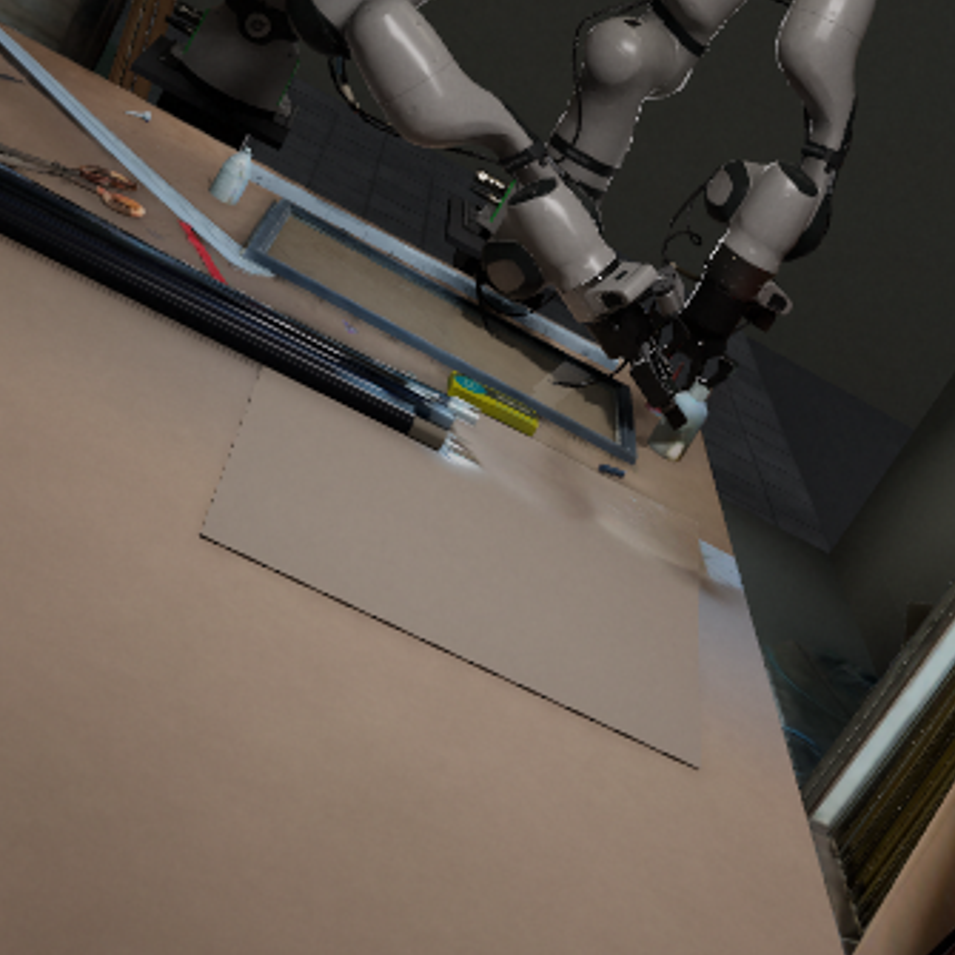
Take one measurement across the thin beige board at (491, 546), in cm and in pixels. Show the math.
Real size ~ 50.7 cm
Opposite edges: (239, 428), (697, 643)
Size in the image = sqrt((697 - 239)**2 + (643 - 428)**2) = 506 px
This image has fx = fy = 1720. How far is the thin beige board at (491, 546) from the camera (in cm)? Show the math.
Depth = focal length * real size / size in the image = 1720 * 50.7 / 506 = 172.3 cm
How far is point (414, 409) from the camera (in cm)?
185.4
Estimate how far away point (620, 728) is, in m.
1.52
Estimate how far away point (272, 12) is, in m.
2.43
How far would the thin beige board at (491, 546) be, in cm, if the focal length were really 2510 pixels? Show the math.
Depth = focal length * real size / size in the image = 2510 * 50.7 / 506 = 251.5 cm
